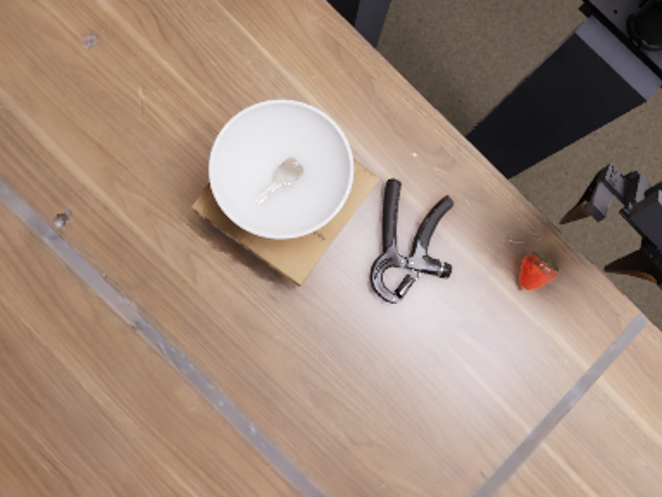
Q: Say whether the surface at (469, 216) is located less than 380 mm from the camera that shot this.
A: no
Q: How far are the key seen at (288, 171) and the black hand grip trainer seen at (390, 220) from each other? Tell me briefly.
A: It's about 157 mm.
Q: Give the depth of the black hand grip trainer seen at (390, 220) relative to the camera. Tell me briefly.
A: About 636 mm from the camera.
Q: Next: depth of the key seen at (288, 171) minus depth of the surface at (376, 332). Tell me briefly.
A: About -97 mm.
